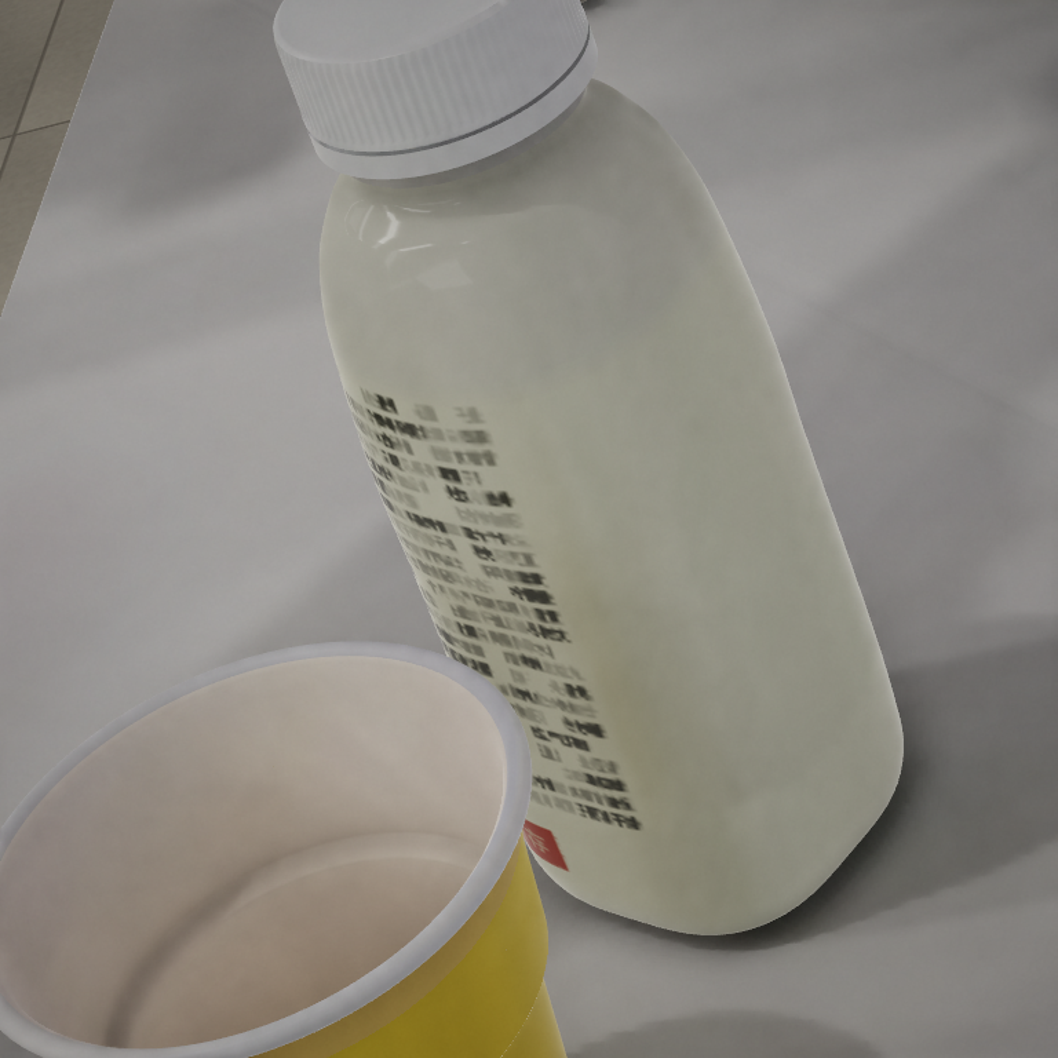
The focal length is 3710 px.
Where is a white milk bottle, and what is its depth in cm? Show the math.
Position in the image: (591, 301)
Endpoints: (385, 510), (785, 372)
Span in the image = √((785 - 385)² + (510 - 372)²) = 423 px
Actual span ≈ 5.7 cm
Distance = focal length × actual span / span in the image = 3710 × 5.7 / 423 = 50.0 cm
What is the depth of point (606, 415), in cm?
48.0
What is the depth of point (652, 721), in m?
0.506
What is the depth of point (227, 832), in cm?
49.0
